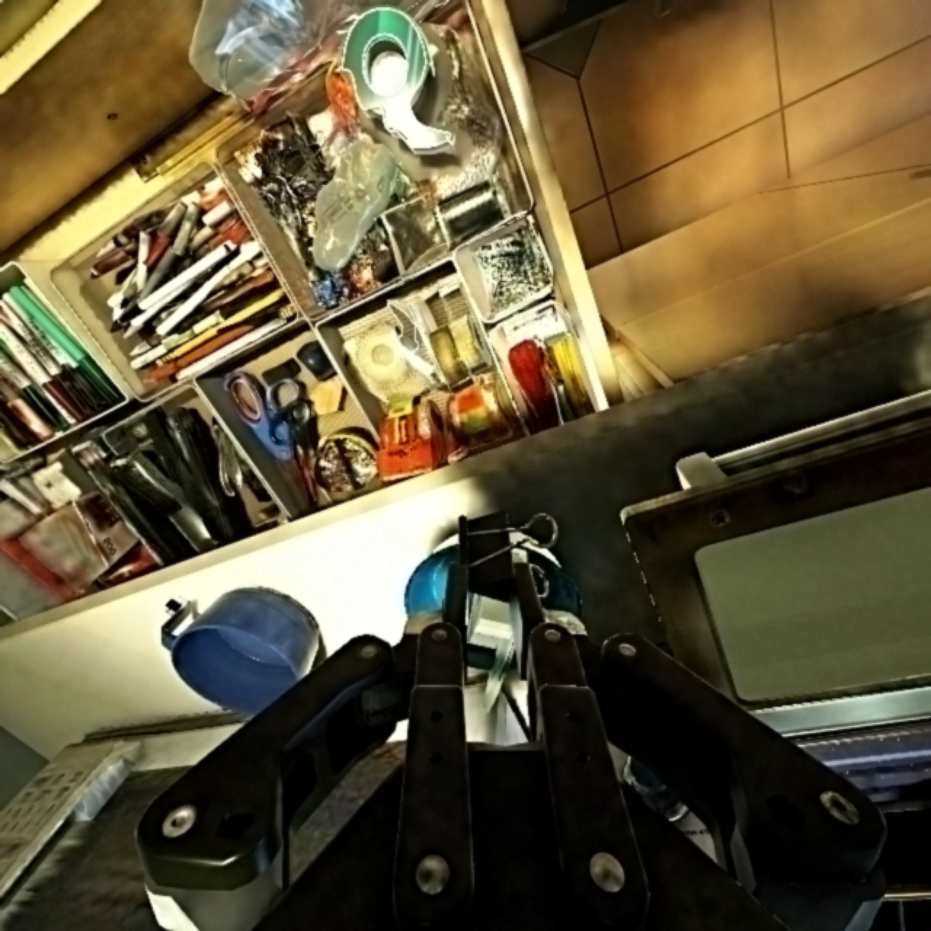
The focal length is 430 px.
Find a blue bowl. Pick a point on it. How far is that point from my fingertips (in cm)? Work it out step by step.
Where the fingertips would meet: at (487, 584), depth ≈ 16.4 cm
Blue bowl: at (250, 656), depth ≈ 40.5 cm
Ahead = object depth - fingertip depth = 40.5 - 16.4 = 24.1 cm
Right of the fingertips ≈ -21.0 cm
Down from the fingertips ≈ 13.5 cm
Straight-line distance = √(ahead² + right² + down²) = √(24.1² + (-21.0)² + 13.5²) = 34.7 cm
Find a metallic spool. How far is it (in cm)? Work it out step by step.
Pixel: (470, 220)
Edges: (440, 227), (505, 194)
Apparent size = √((505 - 440)² + (227 - 194)²) = 73 px
True size ≈ 5.8 cm
Distance from the camera = focal length × true size / apparent size = 430 × 5.8 / 73 = 34.2 cm
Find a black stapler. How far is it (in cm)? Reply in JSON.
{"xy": [149, 463], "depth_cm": 50.7}
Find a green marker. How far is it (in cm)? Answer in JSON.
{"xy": [70, 346], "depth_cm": 46.2}
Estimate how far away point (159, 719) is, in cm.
48.6
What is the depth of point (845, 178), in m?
0.63
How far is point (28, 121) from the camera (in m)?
0.31
